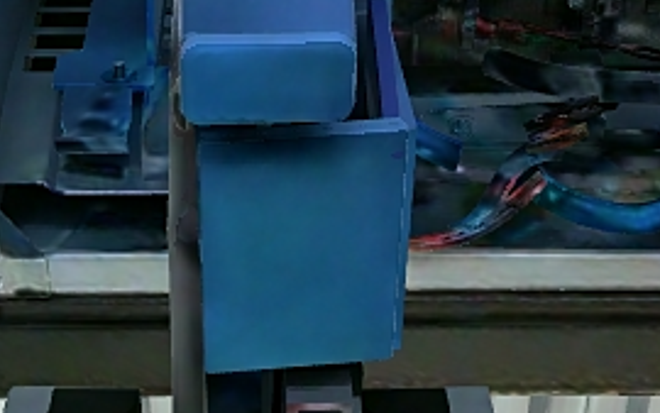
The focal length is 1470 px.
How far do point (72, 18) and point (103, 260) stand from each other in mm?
132

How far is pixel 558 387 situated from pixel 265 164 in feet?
0.75

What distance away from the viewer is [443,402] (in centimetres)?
16.2

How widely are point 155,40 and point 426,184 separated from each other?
0.08 meters

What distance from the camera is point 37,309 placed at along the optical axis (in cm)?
33.1

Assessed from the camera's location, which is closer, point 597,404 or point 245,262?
point 245,262

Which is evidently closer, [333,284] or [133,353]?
[333,284]

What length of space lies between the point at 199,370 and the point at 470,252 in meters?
0.18

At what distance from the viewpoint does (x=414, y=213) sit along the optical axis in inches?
14.28

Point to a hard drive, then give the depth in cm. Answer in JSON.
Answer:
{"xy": [245, 402], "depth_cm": 15.3}

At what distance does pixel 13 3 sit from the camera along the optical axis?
0.37 m

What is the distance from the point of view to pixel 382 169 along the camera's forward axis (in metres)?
0.14

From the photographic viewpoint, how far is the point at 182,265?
0.15 m

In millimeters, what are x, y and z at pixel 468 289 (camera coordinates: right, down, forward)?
(31, 19, 335)

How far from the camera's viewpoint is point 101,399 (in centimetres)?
16.1

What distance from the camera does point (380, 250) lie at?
0.14 meters

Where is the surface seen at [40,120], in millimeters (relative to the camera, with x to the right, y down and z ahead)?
(-69, -20, 347)
